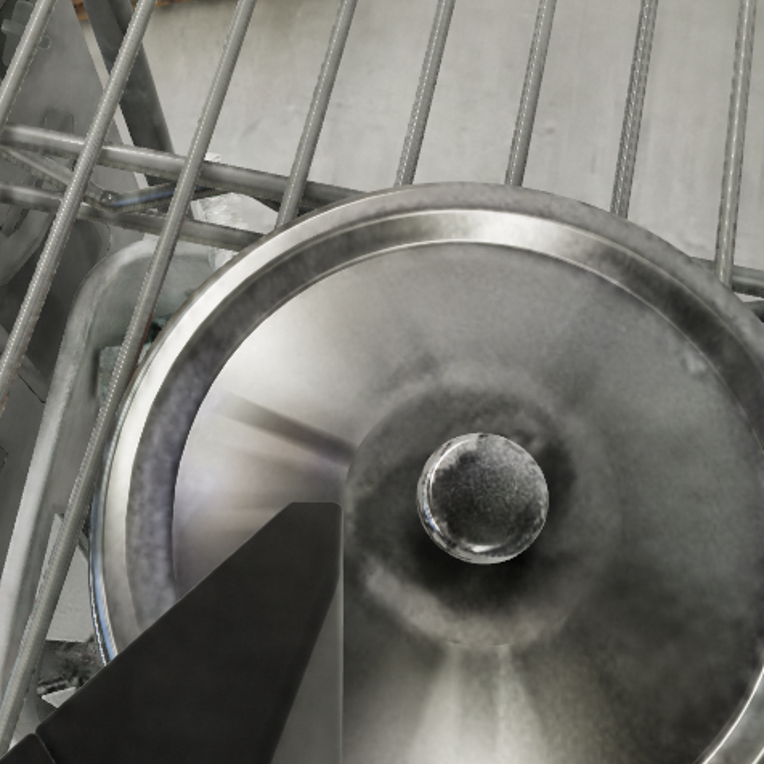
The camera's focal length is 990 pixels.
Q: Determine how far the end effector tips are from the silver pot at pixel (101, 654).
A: 7.0 centimeters.
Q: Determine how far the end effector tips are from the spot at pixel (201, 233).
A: 14.5 centimeters.
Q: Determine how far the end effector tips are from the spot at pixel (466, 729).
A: 5.1 centimeters.
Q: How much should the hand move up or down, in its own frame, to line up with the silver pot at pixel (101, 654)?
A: Down 3.5 centimeters.
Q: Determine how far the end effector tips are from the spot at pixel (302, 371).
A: 6.6 centimeters.
